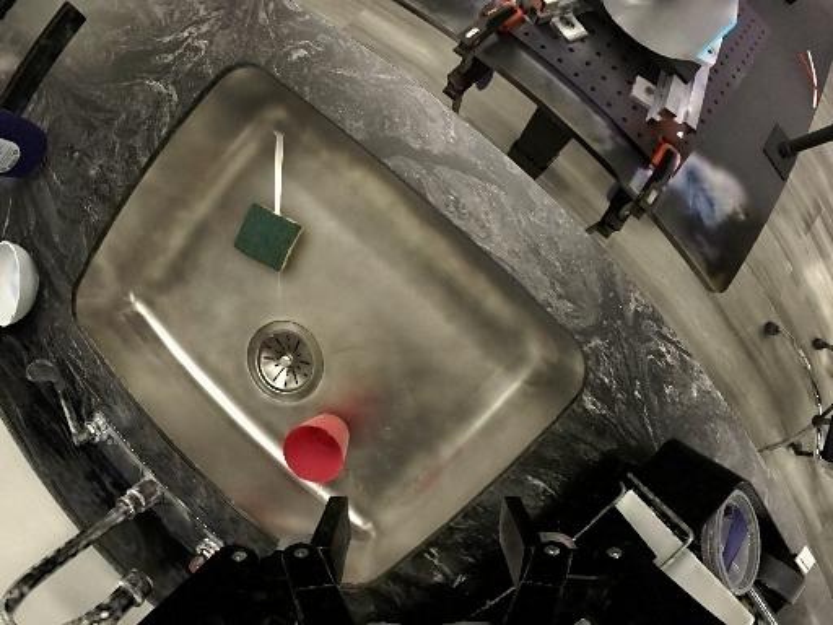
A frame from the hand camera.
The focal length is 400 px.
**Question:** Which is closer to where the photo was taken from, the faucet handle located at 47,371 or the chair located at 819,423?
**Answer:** The faucet handle.

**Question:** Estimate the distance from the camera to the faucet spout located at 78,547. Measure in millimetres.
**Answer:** ~226 mm.

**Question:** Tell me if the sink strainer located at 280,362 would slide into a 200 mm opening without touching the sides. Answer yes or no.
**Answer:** Yes.

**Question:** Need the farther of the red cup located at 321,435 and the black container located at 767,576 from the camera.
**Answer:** The red cup.

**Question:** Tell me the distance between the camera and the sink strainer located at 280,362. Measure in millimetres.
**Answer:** ~531 mm.

